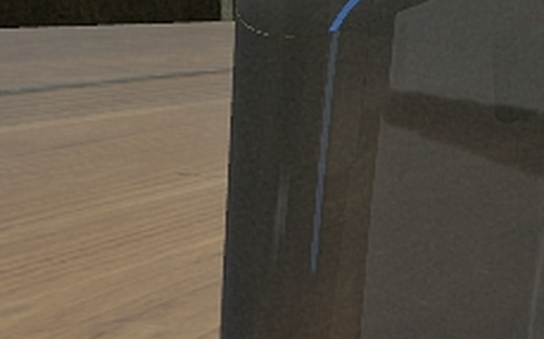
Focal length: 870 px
**Question:** From where the camera sits, does the spot at pixel (17, 288) lie nearer than the spot at pixel (43, 138)?
**Answer:** Yes

**Question:** Is the spot at pixel (138, 280) nearer than 0.1 metres to the camera or not?
**Answer:** No

**Question:** Need depth of the spot at pixel (20, 330) from the camera. I need it in meters. Reply in plain English.
**Answer:** The estimated depth of the spot at pixel (20, 330) from the camera is 0.229 metres.

